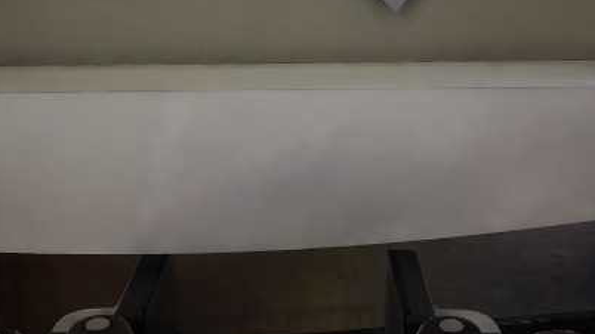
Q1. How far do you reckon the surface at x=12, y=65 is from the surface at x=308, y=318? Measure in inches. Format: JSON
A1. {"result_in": 24}

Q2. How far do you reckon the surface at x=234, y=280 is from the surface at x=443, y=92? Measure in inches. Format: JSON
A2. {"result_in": 28}

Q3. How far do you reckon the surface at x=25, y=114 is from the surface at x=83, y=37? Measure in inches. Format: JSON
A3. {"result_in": 6}

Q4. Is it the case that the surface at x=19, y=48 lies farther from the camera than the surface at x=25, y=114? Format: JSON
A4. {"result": true}

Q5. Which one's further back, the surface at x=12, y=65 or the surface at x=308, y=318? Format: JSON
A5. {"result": "surface at x=308, y=318"}

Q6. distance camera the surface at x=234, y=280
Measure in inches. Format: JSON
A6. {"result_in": 33}

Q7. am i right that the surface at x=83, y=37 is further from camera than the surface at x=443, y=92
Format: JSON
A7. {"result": true}

